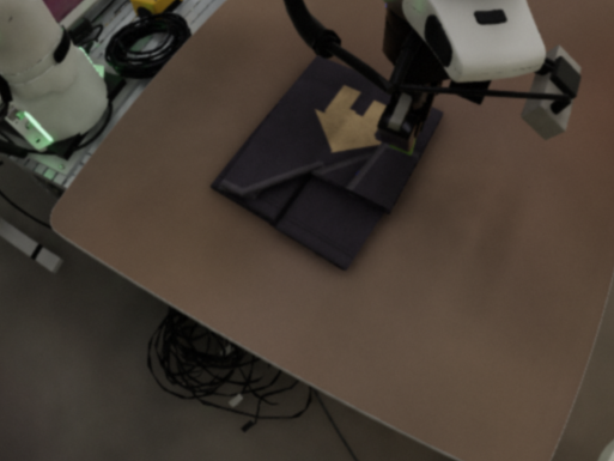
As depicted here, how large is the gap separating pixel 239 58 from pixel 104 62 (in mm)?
356

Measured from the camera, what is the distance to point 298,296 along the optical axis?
0.450 m

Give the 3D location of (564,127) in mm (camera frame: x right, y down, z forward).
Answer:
(176, -73, 287)

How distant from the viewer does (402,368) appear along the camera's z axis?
0.418m

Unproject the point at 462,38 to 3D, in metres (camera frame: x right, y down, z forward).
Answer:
(0.088, -0.110, 0.244)

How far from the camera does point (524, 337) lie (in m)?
0.423

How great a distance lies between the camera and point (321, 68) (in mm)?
542

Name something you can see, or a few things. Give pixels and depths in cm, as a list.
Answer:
- emergency stop button (150, 1): 77.7 cm

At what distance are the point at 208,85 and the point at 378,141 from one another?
226 mm

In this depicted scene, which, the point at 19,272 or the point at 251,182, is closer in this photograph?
the point at 251,182

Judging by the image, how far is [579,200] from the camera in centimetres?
48.1

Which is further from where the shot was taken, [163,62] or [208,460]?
[208,460]

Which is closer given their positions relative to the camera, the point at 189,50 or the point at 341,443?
the point at 189,50

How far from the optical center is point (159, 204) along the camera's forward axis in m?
0.497

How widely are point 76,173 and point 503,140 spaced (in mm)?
625

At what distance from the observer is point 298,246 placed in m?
0.471

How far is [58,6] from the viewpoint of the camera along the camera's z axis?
2.526ft

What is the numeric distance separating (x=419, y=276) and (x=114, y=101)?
0.583 meters
